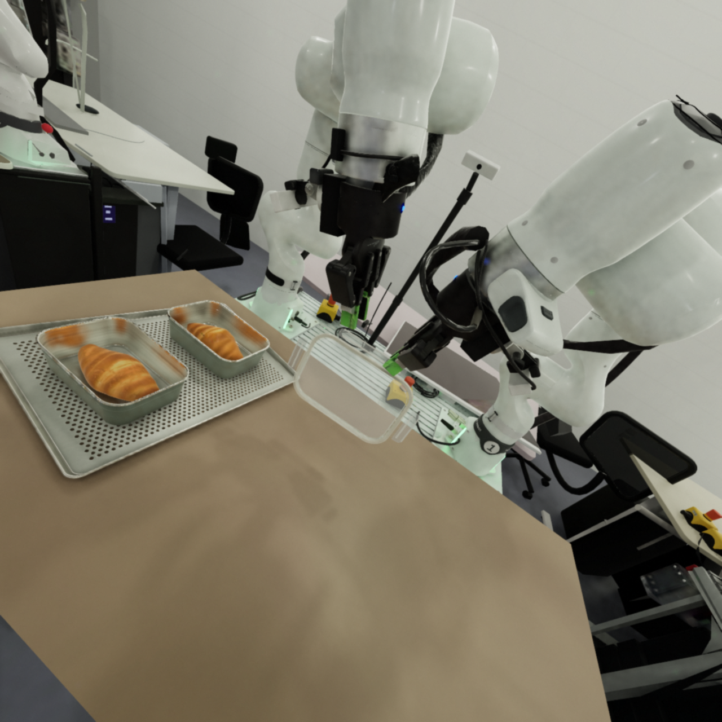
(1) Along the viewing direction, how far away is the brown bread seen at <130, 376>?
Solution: 45.5 centimeters
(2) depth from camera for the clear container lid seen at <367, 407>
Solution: 47.9 centimeters
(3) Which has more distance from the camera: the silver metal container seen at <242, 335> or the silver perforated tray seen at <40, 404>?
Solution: the silver metal container
